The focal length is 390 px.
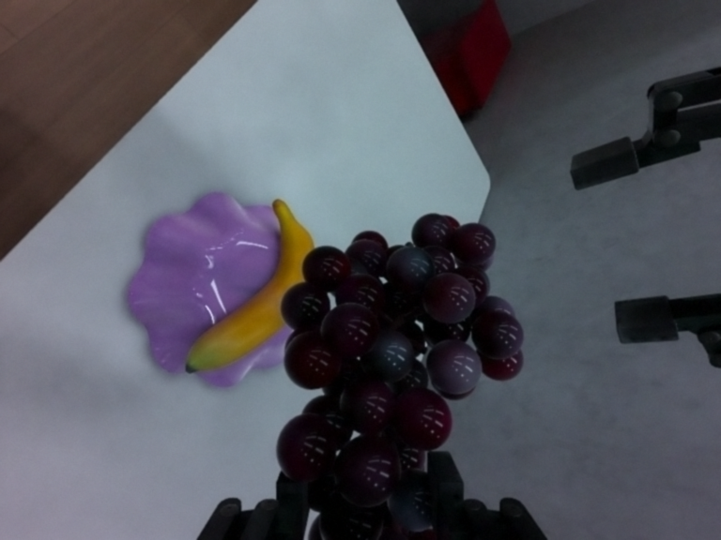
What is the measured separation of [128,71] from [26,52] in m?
0.21

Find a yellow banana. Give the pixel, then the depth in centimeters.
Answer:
[219, 343], 35.3 centimeters

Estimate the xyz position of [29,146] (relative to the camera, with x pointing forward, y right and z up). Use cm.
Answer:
(90.6, -76.4, 28.5)

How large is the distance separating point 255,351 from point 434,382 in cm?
32.8

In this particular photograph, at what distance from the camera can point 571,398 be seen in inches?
22.92

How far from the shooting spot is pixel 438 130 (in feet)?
2.61

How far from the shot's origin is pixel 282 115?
0.52m

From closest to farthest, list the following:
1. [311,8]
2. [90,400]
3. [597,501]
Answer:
[90,400] → [597,501] → [311,8]

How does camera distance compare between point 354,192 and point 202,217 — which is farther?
point 354,192

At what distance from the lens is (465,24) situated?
123.4 centimetres

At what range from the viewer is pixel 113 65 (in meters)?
1.03

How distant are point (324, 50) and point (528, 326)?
56.0 centimetres

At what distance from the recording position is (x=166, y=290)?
377mm

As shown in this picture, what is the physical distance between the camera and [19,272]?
328 millimetres

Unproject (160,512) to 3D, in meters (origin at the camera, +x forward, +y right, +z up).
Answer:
(0.403, -0.206, -0.250)

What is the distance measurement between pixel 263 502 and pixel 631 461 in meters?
0.57

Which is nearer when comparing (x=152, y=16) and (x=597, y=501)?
(x=597, y=501)

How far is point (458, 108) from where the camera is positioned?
1.17m
